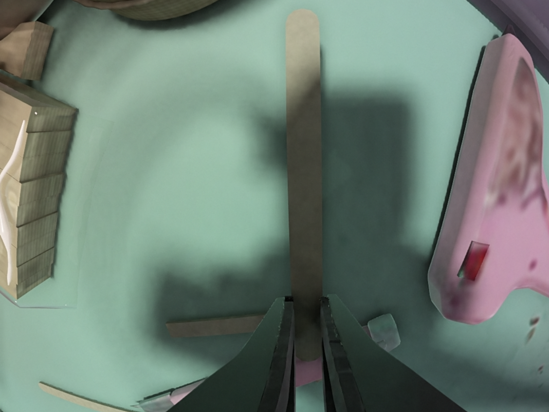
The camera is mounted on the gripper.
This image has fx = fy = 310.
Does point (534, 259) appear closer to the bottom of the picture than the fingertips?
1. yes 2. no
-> 2.
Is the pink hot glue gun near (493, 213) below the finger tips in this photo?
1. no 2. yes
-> 1.
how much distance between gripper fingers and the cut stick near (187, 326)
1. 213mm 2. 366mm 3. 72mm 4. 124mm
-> 3.
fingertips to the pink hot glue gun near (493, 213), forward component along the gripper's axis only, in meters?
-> 0.015m
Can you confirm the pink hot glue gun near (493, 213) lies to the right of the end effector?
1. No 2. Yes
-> 2.
